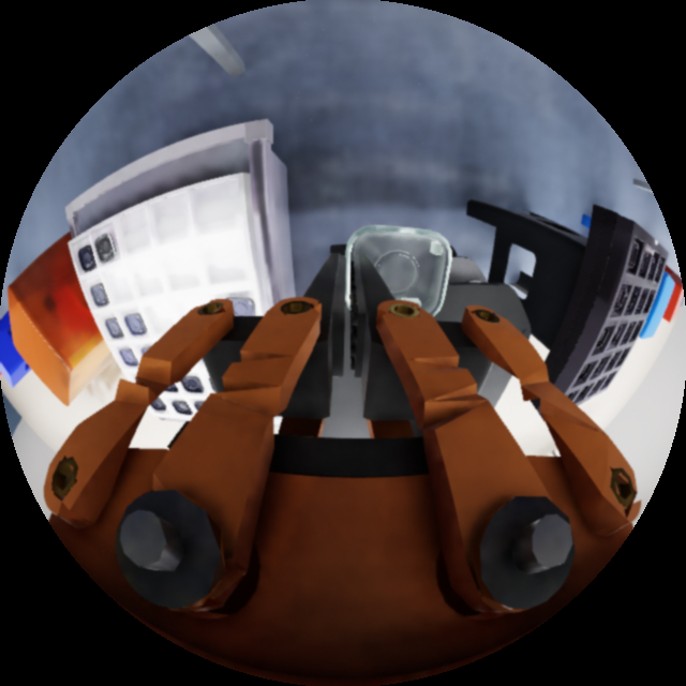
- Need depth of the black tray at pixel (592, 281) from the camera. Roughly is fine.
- 23 cm
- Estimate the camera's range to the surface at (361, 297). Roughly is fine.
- 6 cm
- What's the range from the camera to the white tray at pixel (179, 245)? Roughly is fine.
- 26 cm
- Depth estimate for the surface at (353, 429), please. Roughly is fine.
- 51 cm
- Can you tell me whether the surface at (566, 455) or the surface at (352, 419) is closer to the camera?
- The surface at (566, 455)
